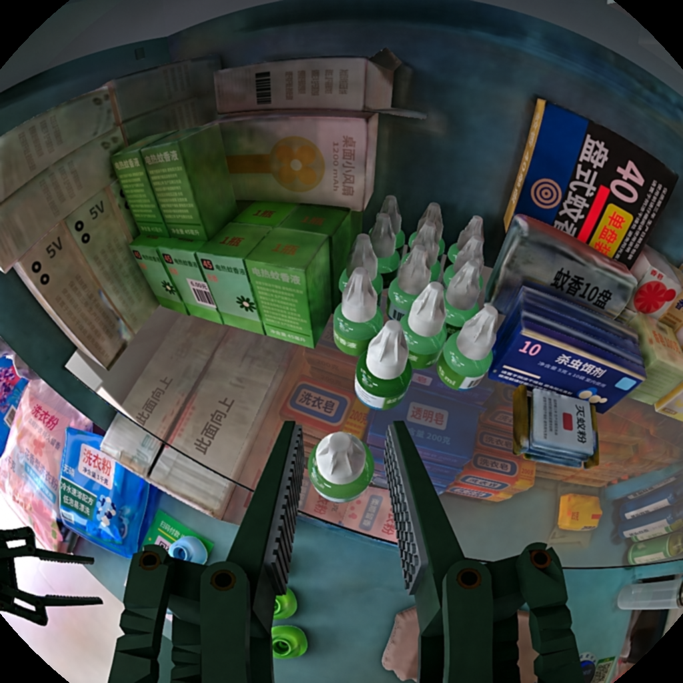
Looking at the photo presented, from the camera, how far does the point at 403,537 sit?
8.0cm

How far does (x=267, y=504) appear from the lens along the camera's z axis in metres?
0.078

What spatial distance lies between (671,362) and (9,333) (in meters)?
0.643

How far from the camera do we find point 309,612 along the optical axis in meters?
0.308

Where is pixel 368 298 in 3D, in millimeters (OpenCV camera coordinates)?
(19, -31, 213)

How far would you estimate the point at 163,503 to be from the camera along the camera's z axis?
397 millimetres

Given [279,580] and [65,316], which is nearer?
[279,580]

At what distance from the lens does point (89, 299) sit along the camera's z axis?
7.80 inches

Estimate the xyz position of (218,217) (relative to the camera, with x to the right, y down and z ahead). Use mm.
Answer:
(-99, -99, 214)

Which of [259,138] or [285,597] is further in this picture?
[285,597]

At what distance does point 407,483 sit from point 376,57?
0.846 feet

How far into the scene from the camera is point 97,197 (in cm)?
17.3

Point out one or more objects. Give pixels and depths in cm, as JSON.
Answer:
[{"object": "large mosquito coil box", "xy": [627, 203], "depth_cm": 15.8}, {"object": "green product box", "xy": [185, 162], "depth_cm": 15.9}, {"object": "beige product box", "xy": [73, 293], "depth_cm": 18.0}]

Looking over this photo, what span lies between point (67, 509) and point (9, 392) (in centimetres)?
34.8

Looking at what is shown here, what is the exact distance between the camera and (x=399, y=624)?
281mm

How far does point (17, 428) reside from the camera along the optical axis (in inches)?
13.28

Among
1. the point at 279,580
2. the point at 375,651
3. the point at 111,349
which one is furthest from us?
the point at 375,651

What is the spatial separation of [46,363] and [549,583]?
409 millimetres
